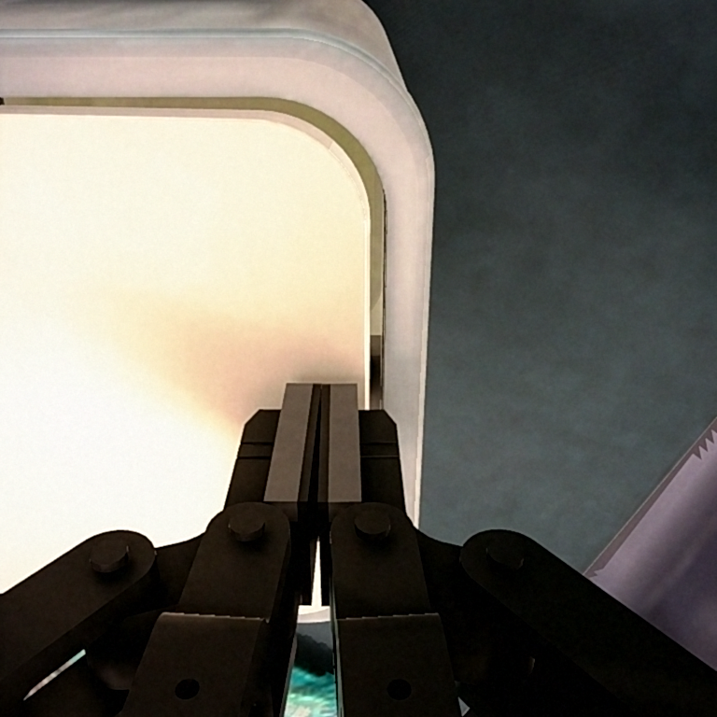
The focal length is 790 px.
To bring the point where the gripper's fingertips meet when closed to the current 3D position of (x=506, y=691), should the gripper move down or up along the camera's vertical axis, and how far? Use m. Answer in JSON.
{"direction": "down", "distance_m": 0.031}

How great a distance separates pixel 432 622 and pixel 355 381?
0.219 ft

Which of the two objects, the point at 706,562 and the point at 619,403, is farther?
the point at 706,562

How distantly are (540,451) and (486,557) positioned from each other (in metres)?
0.278

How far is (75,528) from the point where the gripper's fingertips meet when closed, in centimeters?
6.8

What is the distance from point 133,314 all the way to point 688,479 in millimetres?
537

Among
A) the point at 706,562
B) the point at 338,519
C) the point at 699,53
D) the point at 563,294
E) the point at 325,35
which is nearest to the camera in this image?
the point at 338,519

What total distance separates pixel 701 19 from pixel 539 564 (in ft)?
0.823

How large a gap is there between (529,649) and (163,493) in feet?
0.317

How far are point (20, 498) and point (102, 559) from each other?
0.082 m

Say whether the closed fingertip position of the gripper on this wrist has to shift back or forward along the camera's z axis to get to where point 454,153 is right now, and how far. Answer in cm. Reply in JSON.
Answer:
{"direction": "forward", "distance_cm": 15.5}

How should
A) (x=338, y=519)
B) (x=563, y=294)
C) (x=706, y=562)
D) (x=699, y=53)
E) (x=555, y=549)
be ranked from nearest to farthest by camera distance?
(x=338, y=519)
(x=699, y=53)
(x=563, y=294)
(x=555, y=549)
(x=706, y=562)

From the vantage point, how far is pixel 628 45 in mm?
285

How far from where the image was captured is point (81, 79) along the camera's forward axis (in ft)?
0.435

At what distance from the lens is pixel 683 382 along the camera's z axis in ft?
1.167

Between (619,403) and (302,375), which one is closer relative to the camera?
(302,375)

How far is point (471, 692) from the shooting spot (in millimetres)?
112

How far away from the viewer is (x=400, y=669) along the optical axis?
0.277ft

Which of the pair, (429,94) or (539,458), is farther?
(539,458)

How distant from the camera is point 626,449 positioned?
37.4 cm

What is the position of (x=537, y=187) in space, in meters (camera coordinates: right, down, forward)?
(0.071, -0.068, 0.311)

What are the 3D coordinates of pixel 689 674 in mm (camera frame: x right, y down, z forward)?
(38, 36, 90)

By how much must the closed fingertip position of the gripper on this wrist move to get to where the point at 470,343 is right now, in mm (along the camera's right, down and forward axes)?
(56, -23, 196)

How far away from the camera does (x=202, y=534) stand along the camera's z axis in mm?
117

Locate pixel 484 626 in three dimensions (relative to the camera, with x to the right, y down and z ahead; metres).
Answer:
(0.017, 0.036, 0.105)

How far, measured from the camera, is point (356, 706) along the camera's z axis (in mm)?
81

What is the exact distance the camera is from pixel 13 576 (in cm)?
18.7
